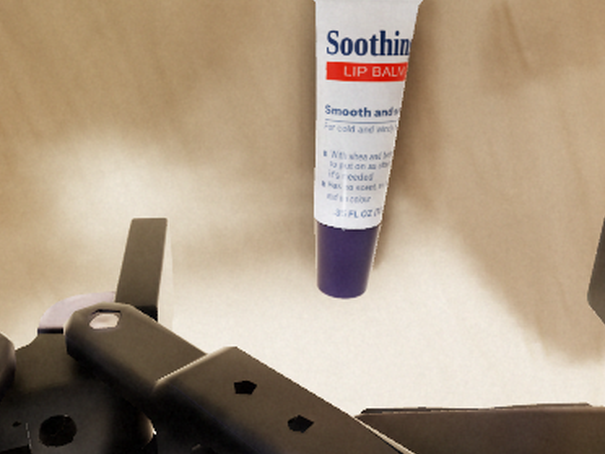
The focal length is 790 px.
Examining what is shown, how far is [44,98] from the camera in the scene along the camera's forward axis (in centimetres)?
20.8

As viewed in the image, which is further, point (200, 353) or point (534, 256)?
point (534, 256)

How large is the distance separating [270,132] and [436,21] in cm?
5.1

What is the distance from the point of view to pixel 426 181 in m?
0.23

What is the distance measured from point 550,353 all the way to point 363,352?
0.06 meters

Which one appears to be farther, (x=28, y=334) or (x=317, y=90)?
(x=28, y=334)

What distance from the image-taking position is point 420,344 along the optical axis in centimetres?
25.1

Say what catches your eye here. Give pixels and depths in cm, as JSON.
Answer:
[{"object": "white tube", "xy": [373, 12], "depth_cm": 20.1}]

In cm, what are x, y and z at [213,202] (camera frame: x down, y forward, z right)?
(-0.7, 22.5, -2.5)

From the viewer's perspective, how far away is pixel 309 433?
0.08 meters

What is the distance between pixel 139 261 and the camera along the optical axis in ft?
0.44

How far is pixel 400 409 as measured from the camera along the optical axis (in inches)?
4.00

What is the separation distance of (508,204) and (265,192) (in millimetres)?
70

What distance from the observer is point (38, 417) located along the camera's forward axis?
0.11m

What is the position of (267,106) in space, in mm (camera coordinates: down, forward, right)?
(-32, 215, -10)

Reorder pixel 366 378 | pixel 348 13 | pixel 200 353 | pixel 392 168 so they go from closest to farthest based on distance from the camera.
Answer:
pixel 200 353, pixel 348 13, pixel 392 168, pixel 366 378

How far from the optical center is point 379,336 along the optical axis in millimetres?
249

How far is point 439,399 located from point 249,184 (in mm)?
99
